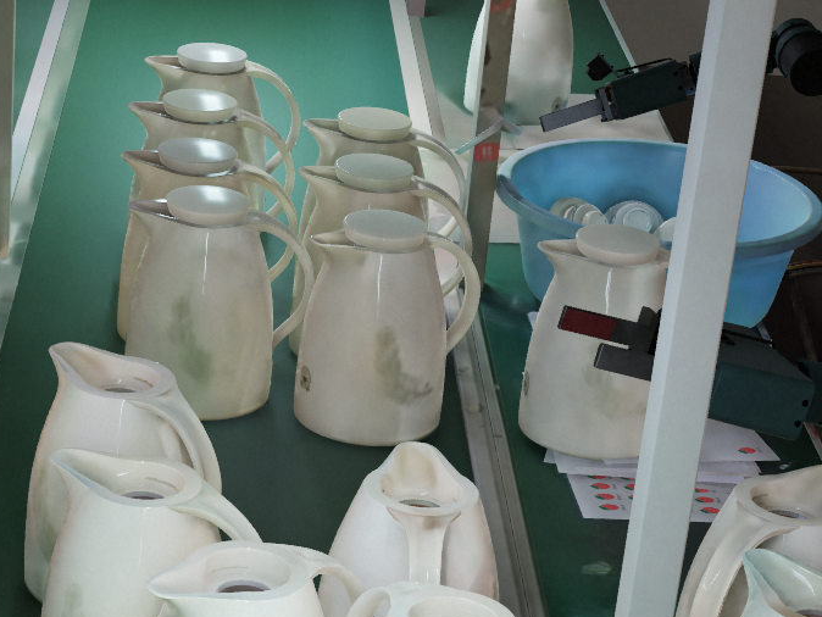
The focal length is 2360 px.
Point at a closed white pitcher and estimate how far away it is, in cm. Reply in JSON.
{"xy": [385, 372], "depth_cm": 230.8}
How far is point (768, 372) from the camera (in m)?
1.68
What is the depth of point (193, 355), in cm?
232.9
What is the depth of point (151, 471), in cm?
182.8
